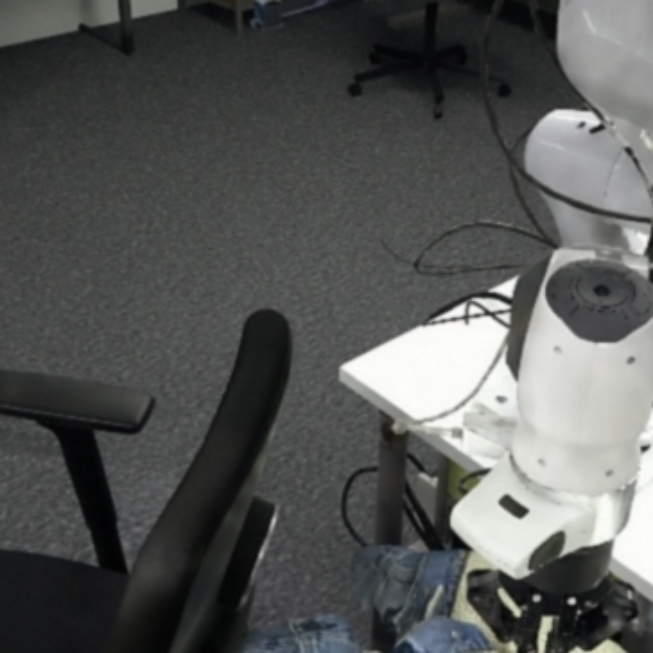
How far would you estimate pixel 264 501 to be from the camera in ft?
3.99

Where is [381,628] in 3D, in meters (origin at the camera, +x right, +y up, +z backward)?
(0.086, -0.470, -1.739)

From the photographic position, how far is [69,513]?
7.835 feet

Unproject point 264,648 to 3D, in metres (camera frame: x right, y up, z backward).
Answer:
(-0.060, -0.314, -1.100)

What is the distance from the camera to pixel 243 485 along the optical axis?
1.04 m

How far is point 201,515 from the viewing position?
99.4 centimetres

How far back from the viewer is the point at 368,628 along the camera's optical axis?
212.6 centimetres

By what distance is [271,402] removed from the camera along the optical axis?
1.11 metres

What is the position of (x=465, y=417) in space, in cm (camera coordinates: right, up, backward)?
(10.7, -7.0, -85.6)

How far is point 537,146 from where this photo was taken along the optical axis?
4.092ft

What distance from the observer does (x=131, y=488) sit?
245.2 cm

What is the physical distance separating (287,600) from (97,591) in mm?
662

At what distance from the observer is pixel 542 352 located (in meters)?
0.68

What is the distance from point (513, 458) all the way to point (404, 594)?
19.49 inches
